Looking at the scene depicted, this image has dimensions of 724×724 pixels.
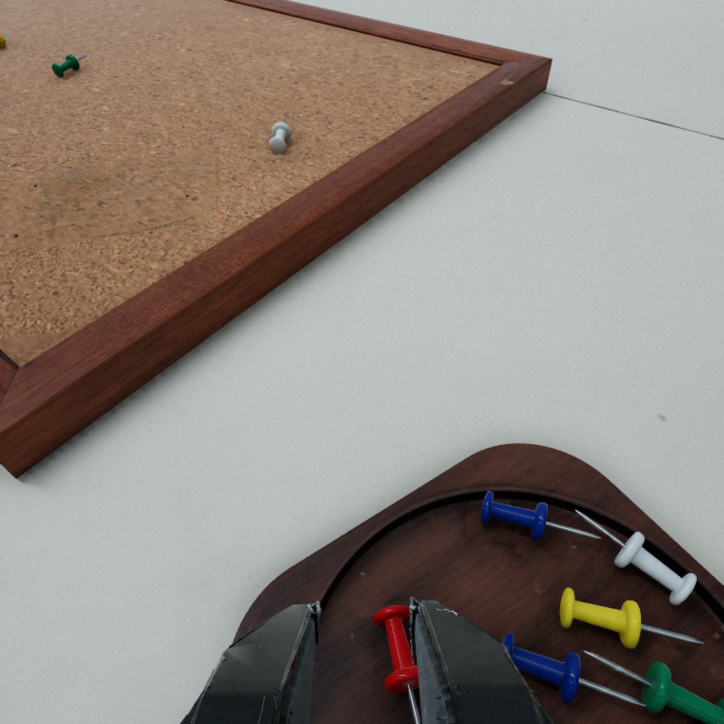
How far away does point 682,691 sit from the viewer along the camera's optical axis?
0.088 m

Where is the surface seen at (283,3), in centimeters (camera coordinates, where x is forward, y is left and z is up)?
(35.4, 5.2, 23.7)

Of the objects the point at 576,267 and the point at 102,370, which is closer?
the point at 102,370

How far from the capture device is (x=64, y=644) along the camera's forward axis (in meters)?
0.112

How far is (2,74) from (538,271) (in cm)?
30.3

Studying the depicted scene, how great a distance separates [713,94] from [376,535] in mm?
301

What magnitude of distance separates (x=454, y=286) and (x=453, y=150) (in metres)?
0.087

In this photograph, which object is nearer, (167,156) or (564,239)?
(564,239)

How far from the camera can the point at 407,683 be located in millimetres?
90

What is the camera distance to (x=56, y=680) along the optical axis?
107mm

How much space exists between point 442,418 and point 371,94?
183mm

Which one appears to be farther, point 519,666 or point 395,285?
point 395,285

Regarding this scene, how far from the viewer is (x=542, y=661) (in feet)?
0.301

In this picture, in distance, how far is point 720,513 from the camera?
4.98 inches

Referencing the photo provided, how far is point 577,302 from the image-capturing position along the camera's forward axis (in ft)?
0.580

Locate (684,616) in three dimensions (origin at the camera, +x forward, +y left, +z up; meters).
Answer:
(0.101, -0.061, -0.048)

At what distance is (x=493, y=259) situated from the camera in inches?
7.59
